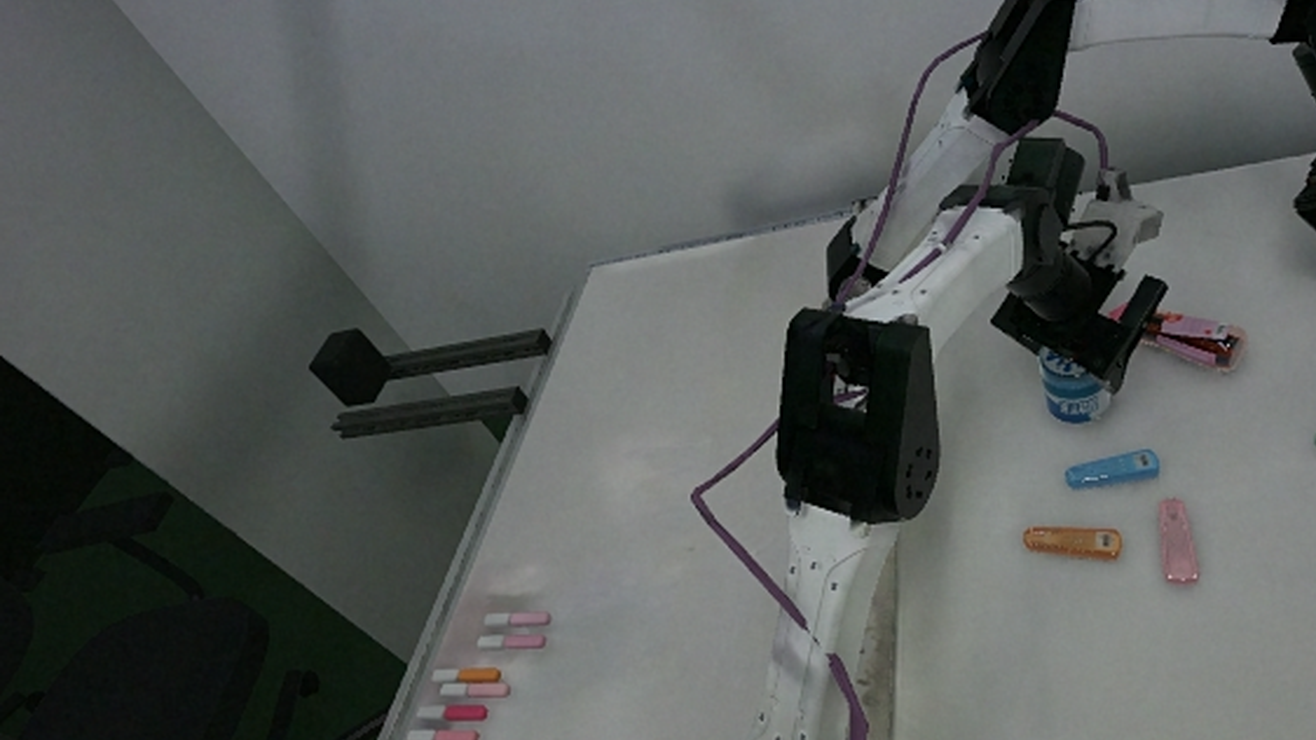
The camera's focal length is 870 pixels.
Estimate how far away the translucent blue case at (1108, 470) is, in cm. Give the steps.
Actual size: about 8.1 cm
Edges: (1072, 478), (1158, 461)
Apparent size = sqrt((1158 - 1072)^2 + (478 - 461)^2) = 88 px
Distance = focal length * actual size / apparent size = 870 * 8.1 / 88 = 80.1 cm
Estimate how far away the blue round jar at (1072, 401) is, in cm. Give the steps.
Actual size: about 6.4 cm
Edges: (1044, 399), (1108, 405)
Apparent size = sqrt((1108 - 1044)^2 + (405 - 399)^2) = 64 px
Distance = focal length * actual size / apparent size = 870 * 6.4 / 64 = 87.0 cm
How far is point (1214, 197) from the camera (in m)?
1.074
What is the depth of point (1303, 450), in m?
0.811
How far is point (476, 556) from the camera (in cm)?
109.0
